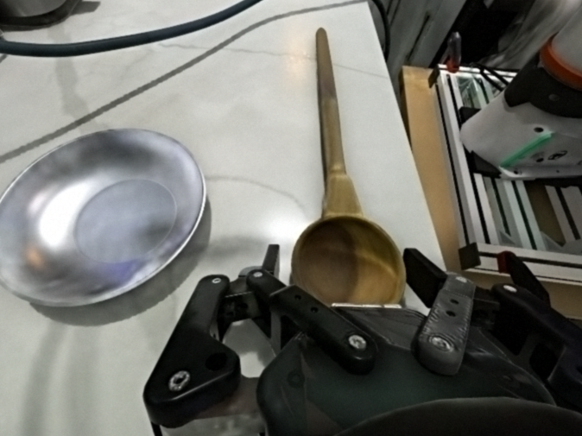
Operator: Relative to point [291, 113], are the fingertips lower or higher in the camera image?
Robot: The fingertips are lower in the camera image.
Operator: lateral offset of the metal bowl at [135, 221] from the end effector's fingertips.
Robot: 15.9 cm left or so.
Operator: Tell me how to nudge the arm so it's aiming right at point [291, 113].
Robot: The move is 3.5 cm left and 10.7 cm up.
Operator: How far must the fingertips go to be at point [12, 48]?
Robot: 27.6 cm in a straight line.
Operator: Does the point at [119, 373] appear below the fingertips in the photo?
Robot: Yes.
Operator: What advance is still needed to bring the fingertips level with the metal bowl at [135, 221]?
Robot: About 1.6 cm, forward only.
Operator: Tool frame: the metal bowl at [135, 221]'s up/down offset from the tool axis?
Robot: Should be 1.8 cm up.
